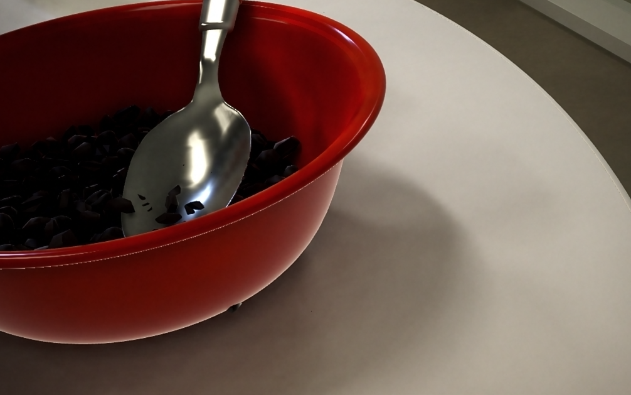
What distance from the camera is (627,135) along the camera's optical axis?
186.3 cm

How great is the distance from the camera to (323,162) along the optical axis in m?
0.297

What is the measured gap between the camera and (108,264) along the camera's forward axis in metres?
0.287

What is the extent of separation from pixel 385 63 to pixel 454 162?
90 mm

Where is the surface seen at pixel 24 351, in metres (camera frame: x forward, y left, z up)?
(0.336, 0.084, -0.044)

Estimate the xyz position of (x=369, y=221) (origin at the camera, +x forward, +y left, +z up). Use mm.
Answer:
(374, -17, -8)

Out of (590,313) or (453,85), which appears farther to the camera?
(453,85)

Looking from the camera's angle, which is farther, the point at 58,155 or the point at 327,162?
the point at 58,155

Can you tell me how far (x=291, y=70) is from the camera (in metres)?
0.387

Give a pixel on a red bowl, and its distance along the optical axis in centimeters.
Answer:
(34,292), 29.6 centimeters

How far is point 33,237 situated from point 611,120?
5.447ft

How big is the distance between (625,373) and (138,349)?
0.436 ft

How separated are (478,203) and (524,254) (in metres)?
0.033

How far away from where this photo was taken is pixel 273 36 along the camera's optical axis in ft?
1.286

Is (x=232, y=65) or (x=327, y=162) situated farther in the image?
(x=232, y=65)

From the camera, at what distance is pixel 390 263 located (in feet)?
1.154

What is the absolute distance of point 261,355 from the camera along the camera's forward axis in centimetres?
32.1

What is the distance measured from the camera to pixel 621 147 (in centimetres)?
183.3
